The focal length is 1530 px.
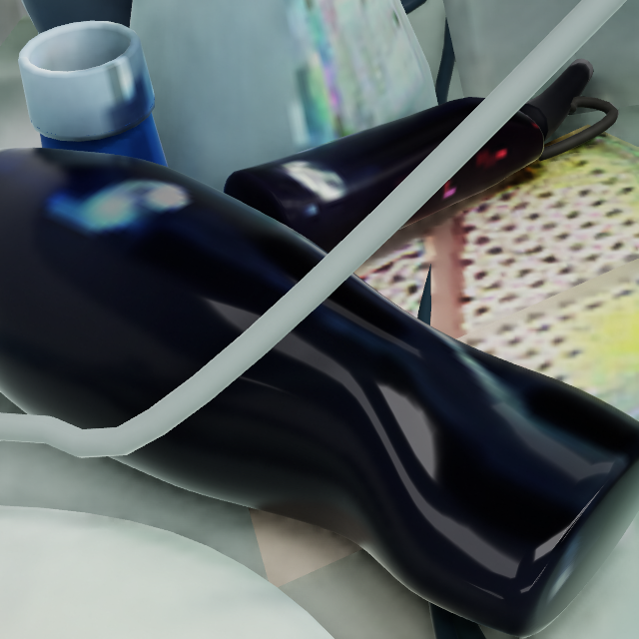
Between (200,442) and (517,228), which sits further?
(517,228)

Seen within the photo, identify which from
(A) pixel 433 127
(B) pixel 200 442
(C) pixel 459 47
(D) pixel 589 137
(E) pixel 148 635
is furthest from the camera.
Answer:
(C) pixel 459 47

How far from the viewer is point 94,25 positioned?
0.511 meters

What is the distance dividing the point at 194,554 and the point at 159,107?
20.4cm

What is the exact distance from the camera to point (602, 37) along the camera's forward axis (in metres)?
0.630

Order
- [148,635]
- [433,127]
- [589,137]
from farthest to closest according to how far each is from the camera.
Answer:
1. [589,137]
2. [433,127]
3. [148,635]

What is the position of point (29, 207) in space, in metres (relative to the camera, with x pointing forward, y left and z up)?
(0.437, 0.083, 0.032)

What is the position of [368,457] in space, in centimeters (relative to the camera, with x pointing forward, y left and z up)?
(38.2, -1.2, -3.5)

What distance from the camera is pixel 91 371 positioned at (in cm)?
41.7

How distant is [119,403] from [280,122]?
0.148 metres

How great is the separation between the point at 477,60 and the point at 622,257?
0.483 ft

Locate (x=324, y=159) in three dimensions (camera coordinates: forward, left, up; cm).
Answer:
(49.4, -0.2, 5.2)

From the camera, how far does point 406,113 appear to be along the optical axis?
21.57 inches

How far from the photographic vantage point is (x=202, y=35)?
0.518 metres

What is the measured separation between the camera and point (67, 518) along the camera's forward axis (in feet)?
1.324

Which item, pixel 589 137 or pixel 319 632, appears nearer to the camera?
pixel 319 632

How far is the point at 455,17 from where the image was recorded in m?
0.653

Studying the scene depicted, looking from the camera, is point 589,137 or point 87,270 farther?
point 589,137

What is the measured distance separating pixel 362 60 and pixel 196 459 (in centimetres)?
17.9

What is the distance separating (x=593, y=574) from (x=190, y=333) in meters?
0.122

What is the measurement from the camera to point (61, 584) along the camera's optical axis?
14.94 inches

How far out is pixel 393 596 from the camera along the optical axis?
40.3 centimetres

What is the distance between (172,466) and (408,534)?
0.262 ft
